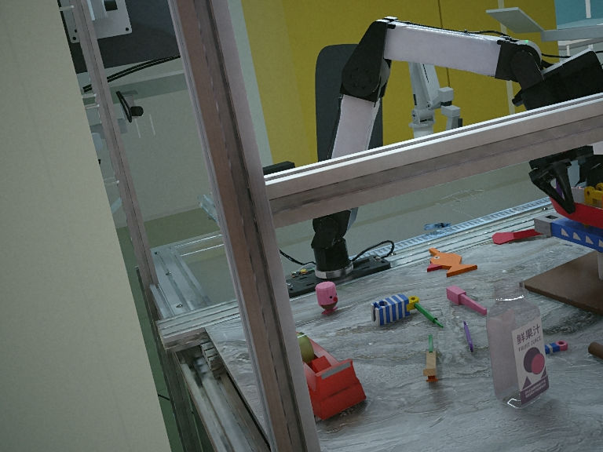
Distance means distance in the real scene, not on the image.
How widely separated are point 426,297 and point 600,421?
0.44 metres

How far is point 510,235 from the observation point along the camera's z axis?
4.570 feet

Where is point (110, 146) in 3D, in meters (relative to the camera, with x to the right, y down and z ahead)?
(-0.363, -0.152, 1.450)

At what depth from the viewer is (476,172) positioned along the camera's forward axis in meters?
0.52

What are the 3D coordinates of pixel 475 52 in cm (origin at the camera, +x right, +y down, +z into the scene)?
(26.8, -26.7, 114.7)

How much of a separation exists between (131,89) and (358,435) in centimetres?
102.4

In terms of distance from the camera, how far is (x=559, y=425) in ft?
2.67

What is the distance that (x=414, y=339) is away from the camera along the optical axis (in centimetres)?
108.2

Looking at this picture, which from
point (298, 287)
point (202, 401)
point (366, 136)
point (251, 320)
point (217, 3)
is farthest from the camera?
point (298, 287)

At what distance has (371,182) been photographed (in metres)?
0.51

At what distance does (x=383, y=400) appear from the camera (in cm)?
93.6

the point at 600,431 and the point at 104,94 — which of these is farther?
the point at 104,94

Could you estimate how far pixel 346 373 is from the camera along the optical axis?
92.7cm

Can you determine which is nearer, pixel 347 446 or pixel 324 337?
pixel 347 446

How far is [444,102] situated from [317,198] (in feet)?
5.38

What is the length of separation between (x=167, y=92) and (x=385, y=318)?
0.88m

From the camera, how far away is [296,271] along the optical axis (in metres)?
1.42
